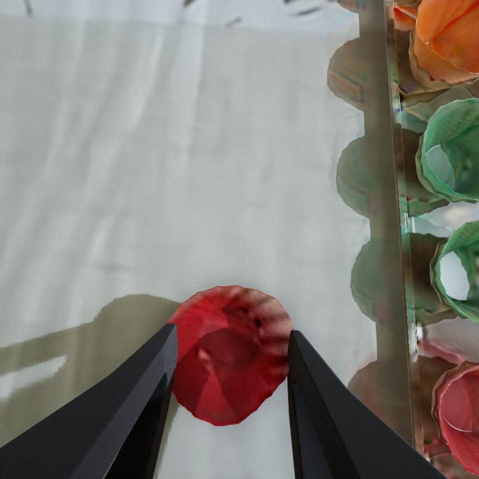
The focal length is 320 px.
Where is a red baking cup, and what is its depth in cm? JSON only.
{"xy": [254, 322], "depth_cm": 12.6}
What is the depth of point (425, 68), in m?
0.142
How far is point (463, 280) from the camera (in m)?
0.139
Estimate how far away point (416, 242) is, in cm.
14.4
